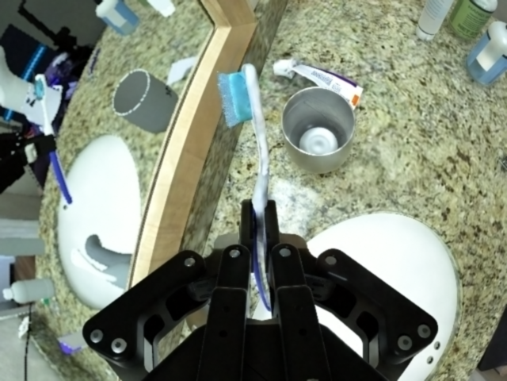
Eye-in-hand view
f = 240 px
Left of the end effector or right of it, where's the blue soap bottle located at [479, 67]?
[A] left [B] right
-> B
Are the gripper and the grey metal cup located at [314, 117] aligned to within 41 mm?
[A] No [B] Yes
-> A
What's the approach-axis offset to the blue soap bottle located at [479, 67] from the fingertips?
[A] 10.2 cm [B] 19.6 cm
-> B
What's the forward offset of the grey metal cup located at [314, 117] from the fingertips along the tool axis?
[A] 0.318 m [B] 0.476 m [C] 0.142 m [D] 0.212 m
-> D
